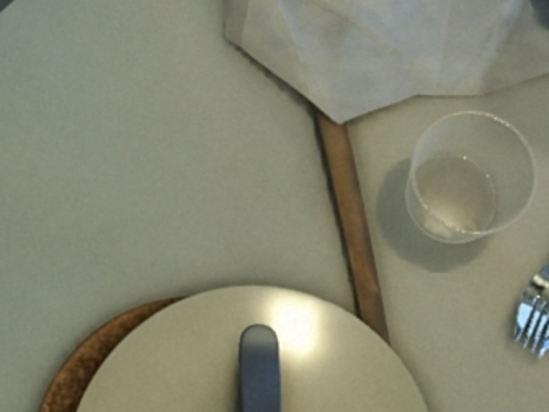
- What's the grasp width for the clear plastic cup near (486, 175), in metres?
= 0.075
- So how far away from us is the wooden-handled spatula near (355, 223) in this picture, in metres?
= 0.731
